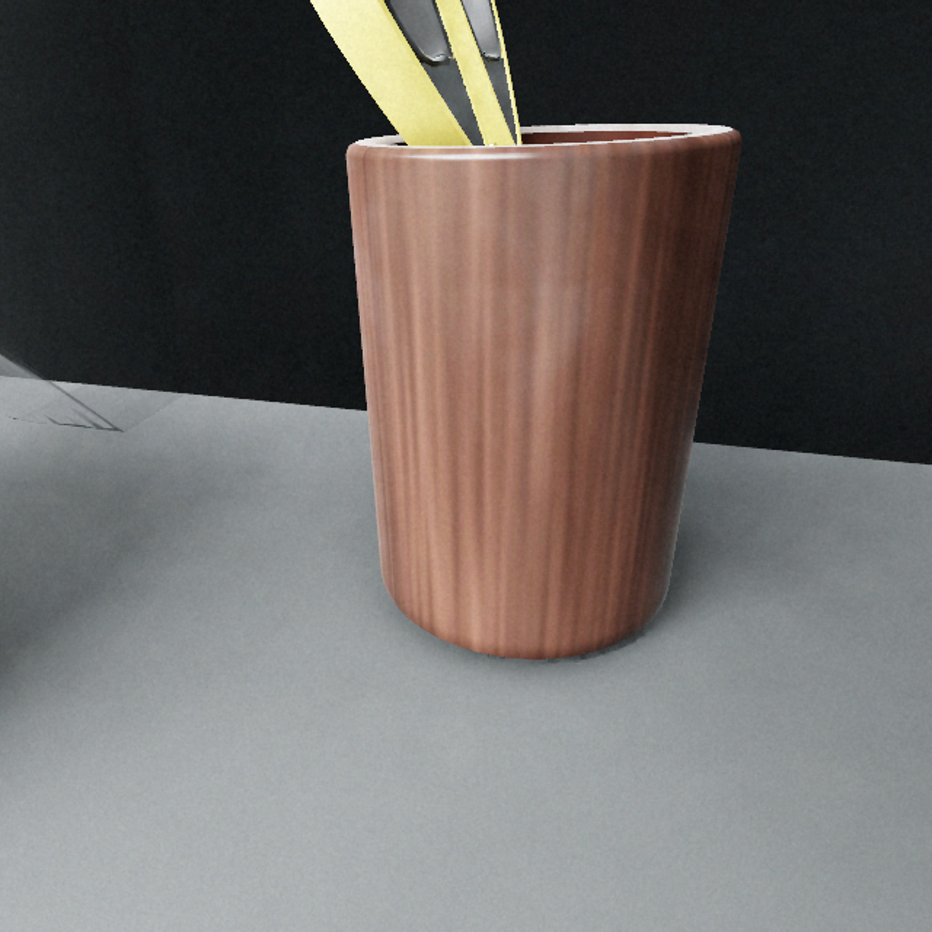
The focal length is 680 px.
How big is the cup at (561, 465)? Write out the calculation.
Actual span ≈ 12.8 cm
Opposite edges: (543, 126), (572, 656)
Span in pixels = √((572 − 543)² + (656 − 126)²) = 531 px
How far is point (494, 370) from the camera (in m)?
0.124
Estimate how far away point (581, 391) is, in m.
0.125
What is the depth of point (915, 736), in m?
0.136
